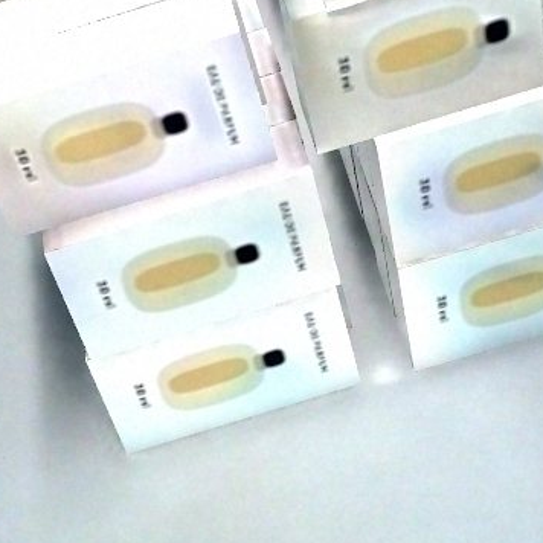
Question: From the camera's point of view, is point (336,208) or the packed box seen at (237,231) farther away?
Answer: Point (336,208)

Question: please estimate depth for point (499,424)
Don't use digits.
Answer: Five hundred thirteen millimetres

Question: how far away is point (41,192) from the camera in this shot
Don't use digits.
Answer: Four hundred seventy millimetres

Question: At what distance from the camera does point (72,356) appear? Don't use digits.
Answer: Five hundred eighty-seven millimetres

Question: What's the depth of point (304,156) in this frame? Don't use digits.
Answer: Four hundred seventy-six millimetres

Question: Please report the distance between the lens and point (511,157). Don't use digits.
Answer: Four hundred eighty-four millimetres

